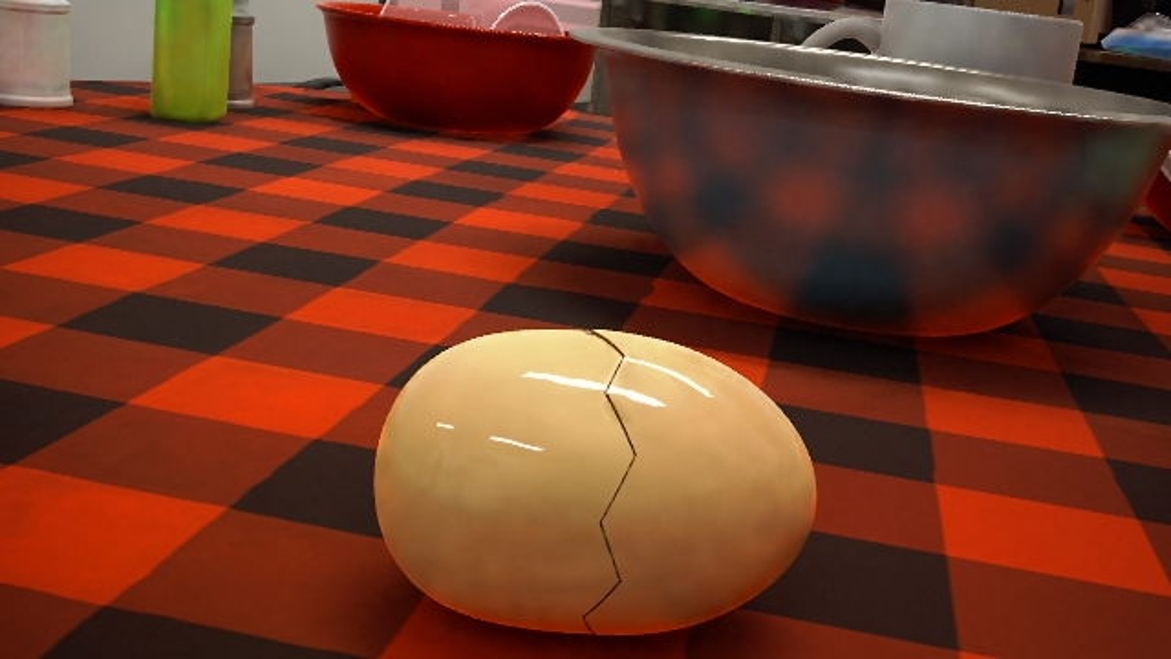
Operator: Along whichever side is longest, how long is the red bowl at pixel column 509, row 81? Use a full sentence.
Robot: The longest side of the red bowl at pixel column 509, row 81 is approximately 13.5 centimeters.
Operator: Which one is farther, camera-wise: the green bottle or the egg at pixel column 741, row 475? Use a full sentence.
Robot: Comparing how far the green bottle and the egg at pixel column 741, row 475 are from the camera, the farther is the green bottle.
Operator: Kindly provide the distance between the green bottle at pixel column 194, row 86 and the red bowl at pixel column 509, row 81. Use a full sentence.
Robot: The straight-line distance between the green bottle at pixel column 194, row 86 and the red bowl at pixel column 509, row 81 is 16.1 centimeters.
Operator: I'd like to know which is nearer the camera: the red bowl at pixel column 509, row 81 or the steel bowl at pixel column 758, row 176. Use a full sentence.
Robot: In the comparison between the red bowl at pixel column 509, row 81 and the steel bowl at pixel column 758, row 176, the closer to the camera is the steel bowl.
